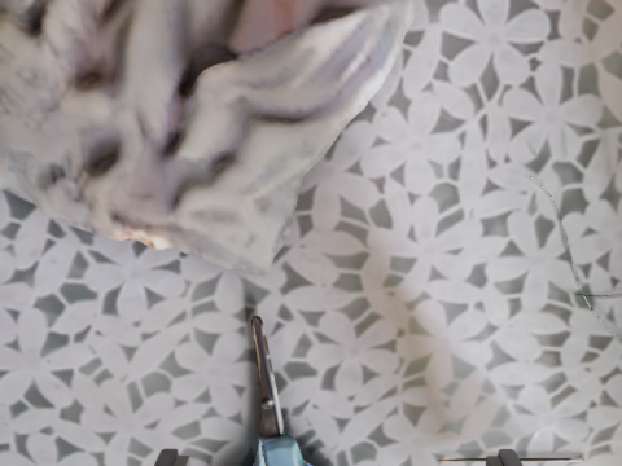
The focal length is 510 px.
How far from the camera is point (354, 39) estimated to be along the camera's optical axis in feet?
0.476

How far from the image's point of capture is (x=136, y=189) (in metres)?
0.157

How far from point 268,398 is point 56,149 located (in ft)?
0.353

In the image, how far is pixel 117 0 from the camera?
0.449 feet

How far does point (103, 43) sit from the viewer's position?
14.1 cm

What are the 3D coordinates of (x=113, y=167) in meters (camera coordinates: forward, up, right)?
(0.152, 0.020, -0.058)

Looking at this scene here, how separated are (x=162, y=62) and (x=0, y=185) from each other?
6.7 cm

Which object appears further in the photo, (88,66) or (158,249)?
(158,249)

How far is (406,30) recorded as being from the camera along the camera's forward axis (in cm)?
15.1

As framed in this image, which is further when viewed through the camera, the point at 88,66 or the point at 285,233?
the point at 285,233

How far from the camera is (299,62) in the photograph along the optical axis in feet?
0.472

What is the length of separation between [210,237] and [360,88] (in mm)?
66

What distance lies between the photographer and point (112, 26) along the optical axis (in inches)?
5.45

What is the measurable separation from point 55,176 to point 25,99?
0.024m

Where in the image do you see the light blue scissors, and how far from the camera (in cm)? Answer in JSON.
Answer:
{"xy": [284, 454], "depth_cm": 19.1}

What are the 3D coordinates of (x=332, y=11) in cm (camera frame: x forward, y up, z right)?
(14.1, 6.3, 0.6)

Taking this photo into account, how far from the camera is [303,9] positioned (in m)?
0.139
